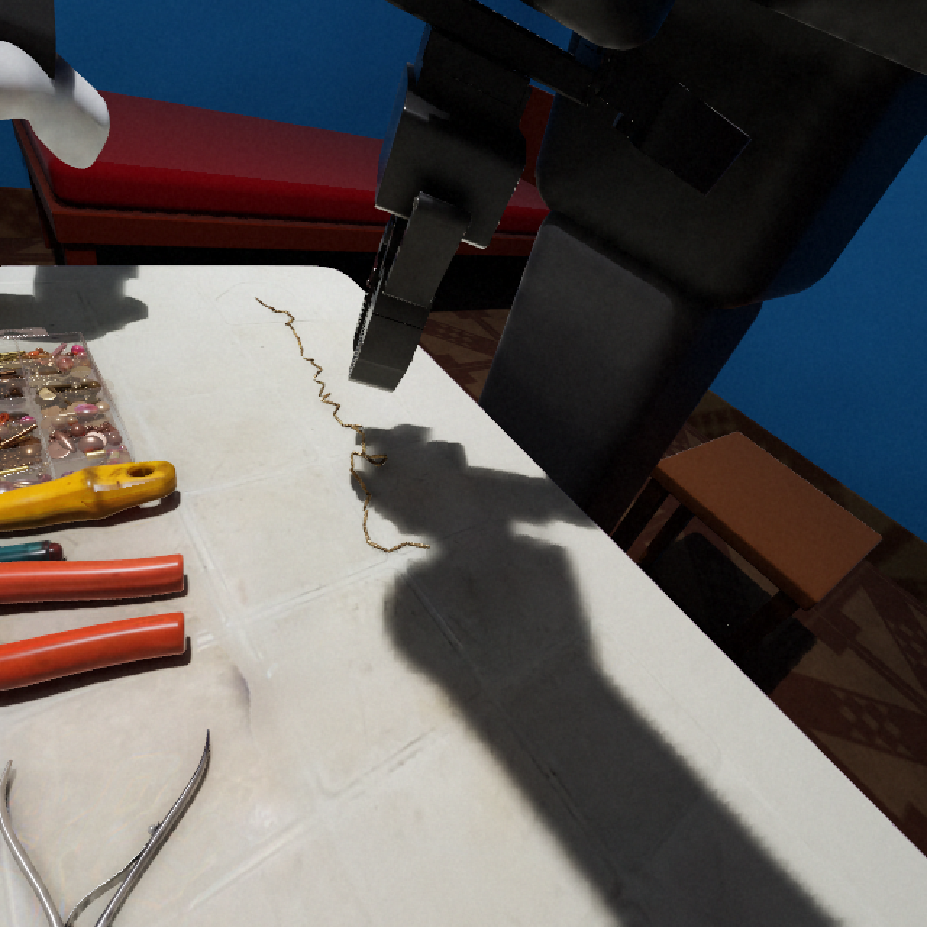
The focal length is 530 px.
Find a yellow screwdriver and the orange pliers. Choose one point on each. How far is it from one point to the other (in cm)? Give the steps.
Yellow screwdriver: at (109, 484), depth ≈ 27.1 cm
Orange pliers: at (16, 669), depth ≈ 20.1 cm
Gap in the image plane ≈ 6.9 cm
Depth gap = 27.1 − 20.1 = 7.0 cm
Total distance = √(gap in the image plane² + depth gap²) = √(6.9² + 7.0²) = 9.8 cm
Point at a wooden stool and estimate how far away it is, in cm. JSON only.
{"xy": [751, 494], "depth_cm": 96.5}
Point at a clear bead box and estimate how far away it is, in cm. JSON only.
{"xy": [65, 455], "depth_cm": 29.8}
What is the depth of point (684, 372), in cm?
43.1
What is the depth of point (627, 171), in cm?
37.5
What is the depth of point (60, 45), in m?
1.496
